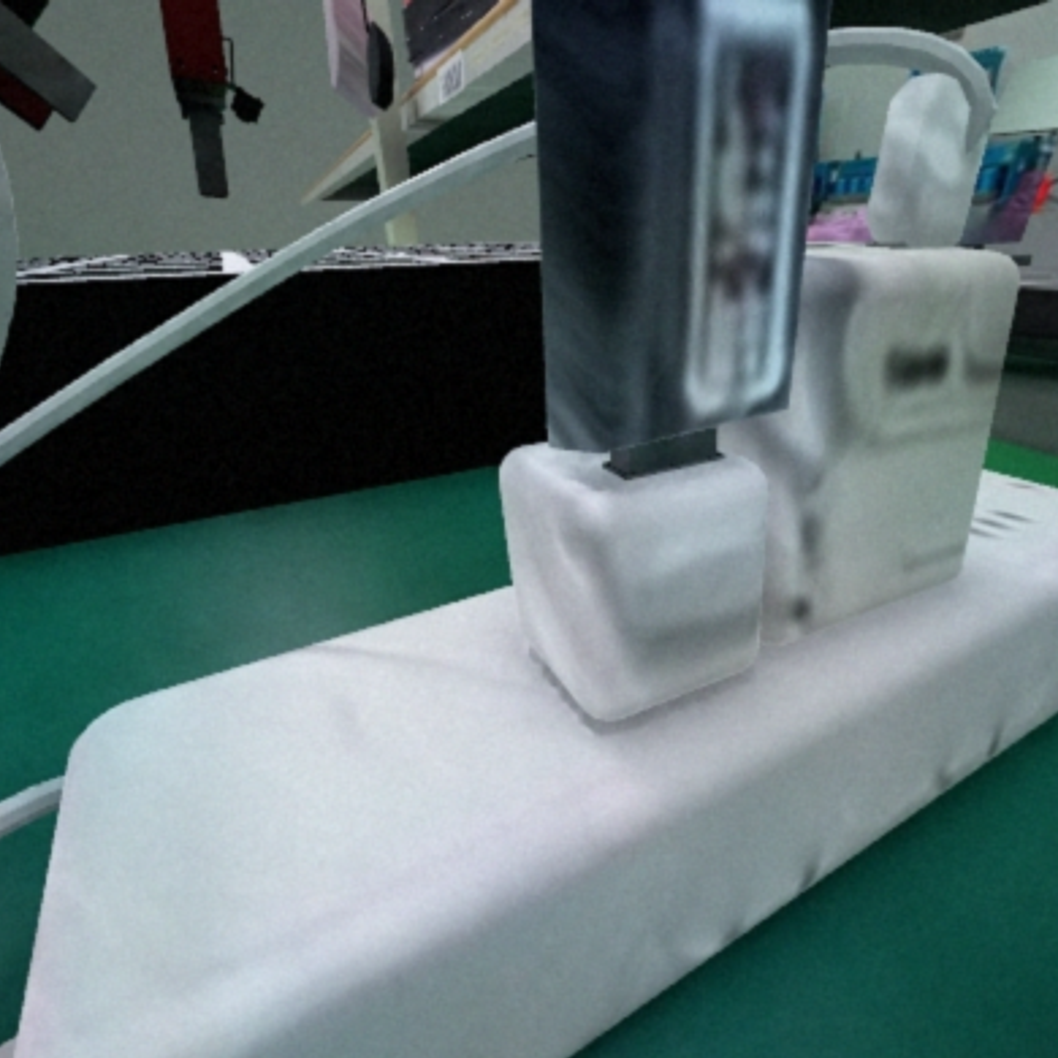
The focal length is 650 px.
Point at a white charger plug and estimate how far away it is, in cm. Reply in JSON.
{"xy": [937, 107], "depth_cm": 8.3}
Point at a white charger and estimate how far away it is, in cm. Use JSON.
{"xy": [657, 565], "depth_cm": 7.1}
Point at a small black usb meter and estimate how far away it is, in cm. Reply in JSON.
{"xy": [712, 172], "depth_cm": 5.8}
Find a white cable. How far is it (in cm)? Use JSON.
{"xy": [378, 215], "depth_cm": 10.9}
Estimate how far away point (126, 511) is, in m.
0.212
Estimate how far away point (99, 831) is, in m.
0.068
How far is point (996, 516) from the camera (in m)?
0.132
